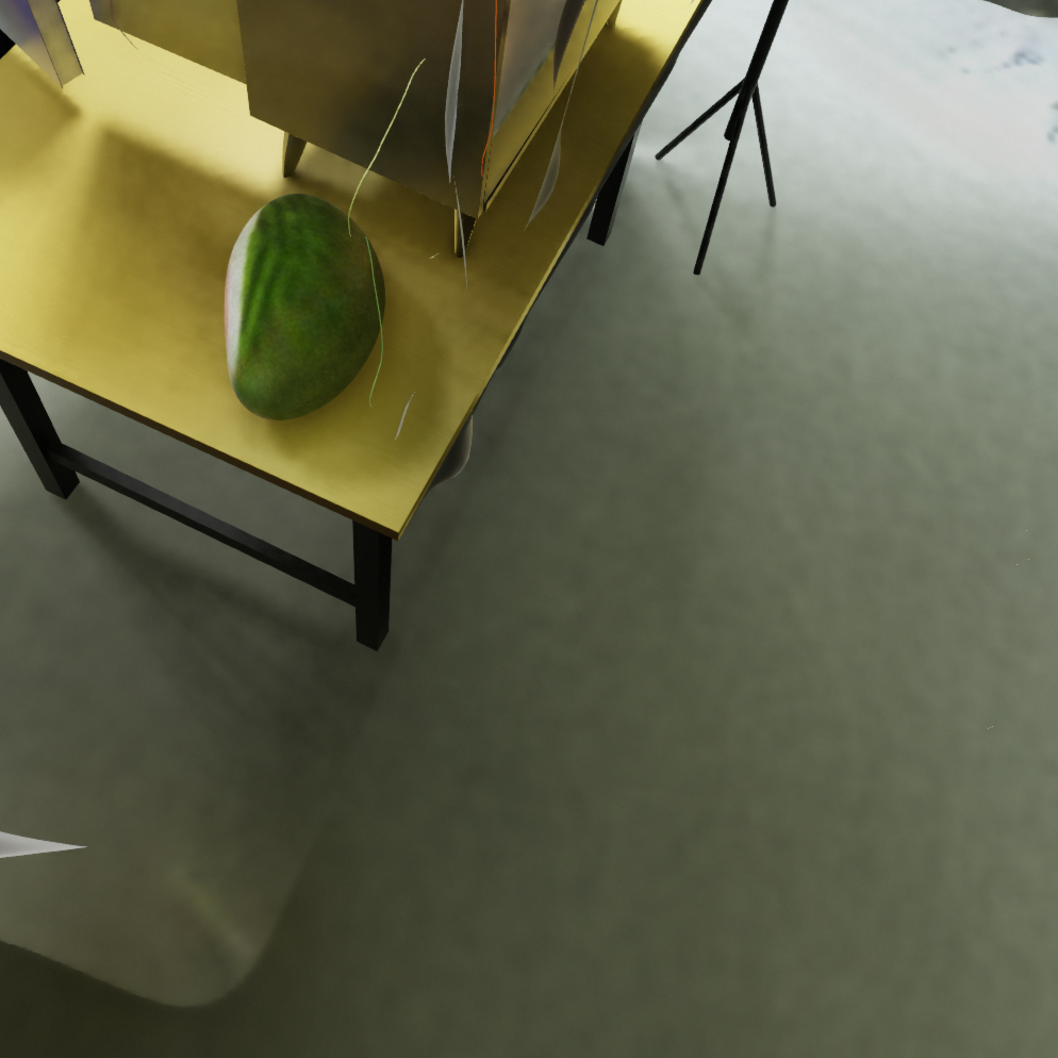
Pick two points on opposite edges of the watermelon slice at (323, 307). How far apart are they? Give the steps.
Real size ≈ 18.6 cm
Opposite edges: (224, 307), (385, 307)
Size in the image = 385 − 224 = 161 px
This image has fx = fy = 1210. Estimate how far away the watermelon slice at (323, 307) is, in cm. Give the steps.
Distance from the camera = focal length × real size / size in the image = 1210 × 18.6 / 161 = 139.8 cm
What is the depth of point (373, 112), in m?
1.409
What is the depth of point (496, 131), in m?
1.390
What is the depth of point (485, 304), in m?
1.571
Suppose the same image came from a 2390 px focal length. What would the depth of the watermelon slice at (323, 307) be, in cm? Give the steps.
Distance from the camera = focal length × real size / size in the image = 2390 × 18.6 / 161 = 276.1 cm
